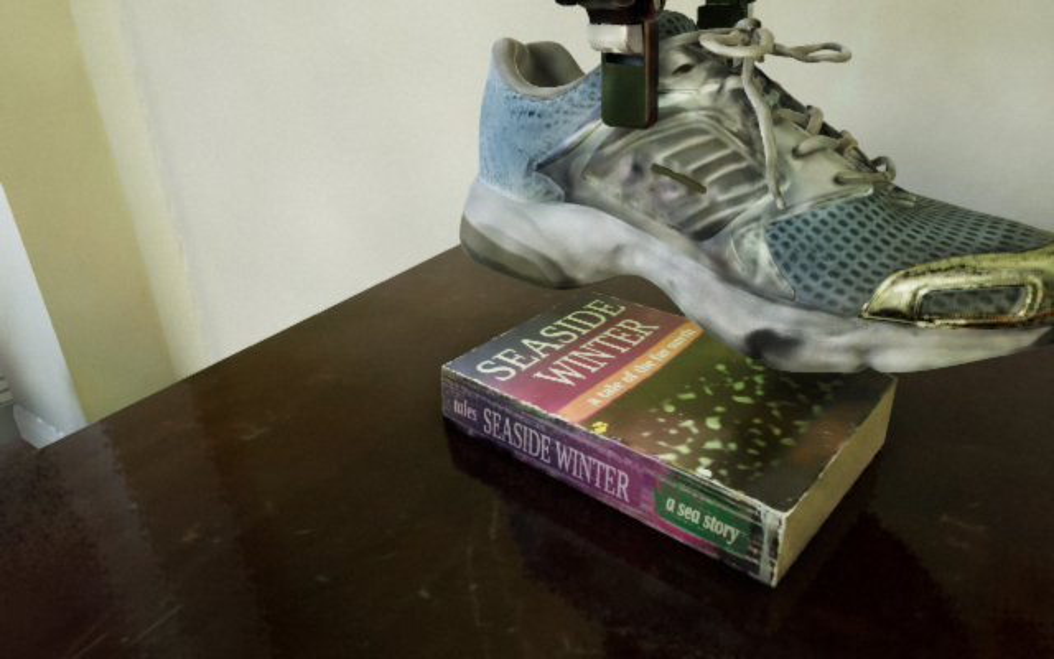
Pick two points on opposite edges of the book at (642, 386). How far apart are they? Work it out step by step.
Real size ≈ 16.8 cm
Edges: (518, 324), (849, 489)
Apparent size = √((849 - 518)² + (489 - 324)²) = 370 px
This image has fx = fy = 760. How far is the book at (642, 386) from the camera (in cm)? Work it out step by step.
Distance from the camera = focal length · real size / apparent size = 760 · 16.8 / 370 = 34.5 cm
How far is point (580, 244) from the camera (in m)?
0.333
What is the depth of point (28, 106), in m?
1.285
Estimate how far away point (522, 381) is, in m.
0.337
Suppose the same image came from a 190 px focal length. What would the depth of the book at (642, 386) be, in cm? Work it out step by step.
Distance from the camera = focal length · real size / apparent size = 190 · 16.8 / 370 = 8.6 cm
